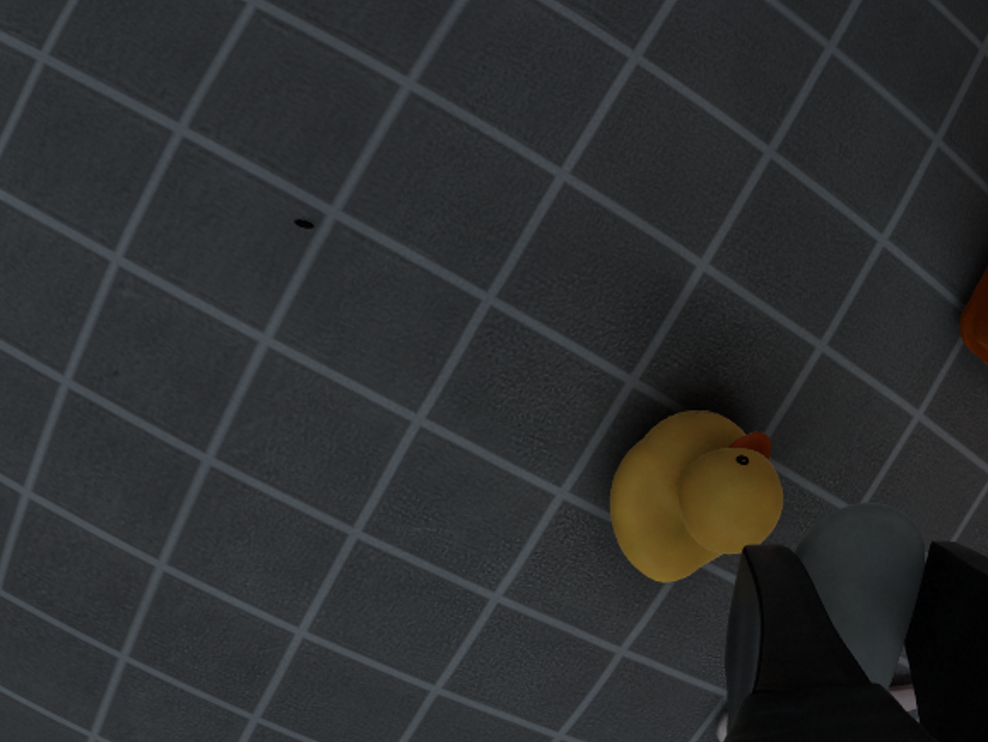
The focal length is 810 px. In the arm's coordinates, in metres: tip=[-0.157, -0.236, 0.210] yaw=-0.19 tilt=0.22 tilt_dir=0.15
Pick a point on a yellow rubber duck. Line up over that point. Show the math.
Yellow rubber duck: at (708, 500)
Where the gripper would land: (635, 395)
Error right in the image ≈ 0.008 m
Error up in the image ≈ -0.017 m
Image right, in the arm's axes = (cos(yaw), sin(yaw)) = (cos(-0.19), sin(-0.19)) = (0.982, -0.189)
Image up, in the arm's axes = (-sin(yaw), cos(yaw)) = (0.189, 0.982)
Move = error right · image right + error up · image up = 0.008 · (0.982, -0.189) + (-0.017) · (0.189, 0.982) = (0.005, -0.018) m
New position = tip + move = (-0.157, -0.236) + (0.005, -0.018) = (-0.152, -0.254) m
Distance to move = √(0.005² + (-0.018)²) = 0.019 m
Lined up already (within 0.02 m)? 0.019 < 0.02, so yes
